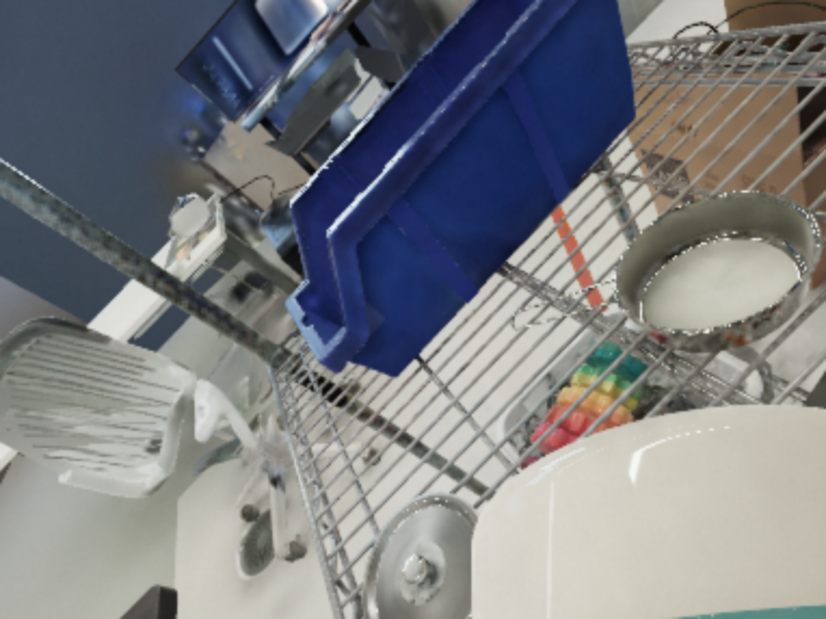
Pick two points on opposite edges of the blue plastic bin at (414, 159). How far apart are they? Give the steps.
Actual size ≈ 17.2 cm
Opposite edges: (404, 73), (553, 208)
Size in pixels = √((553 − 404)² + (208 − 73)²) = 201 px
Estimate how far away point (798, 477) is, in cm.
7.7
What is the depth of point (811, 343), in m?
0.890
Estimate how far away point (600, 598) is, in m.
0.078
